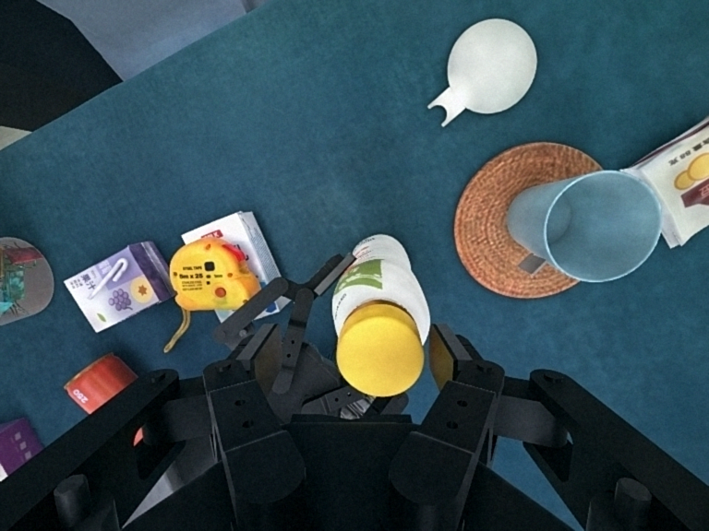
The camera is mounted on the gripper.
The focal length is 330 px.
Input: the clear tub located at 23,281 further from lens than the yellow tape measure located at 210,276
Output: yep
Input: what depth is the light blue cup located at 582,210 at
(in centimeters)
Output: around 30.6 centimeters
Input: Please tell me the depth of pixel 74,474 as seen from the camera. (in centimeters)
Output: around 6.7 centimeters
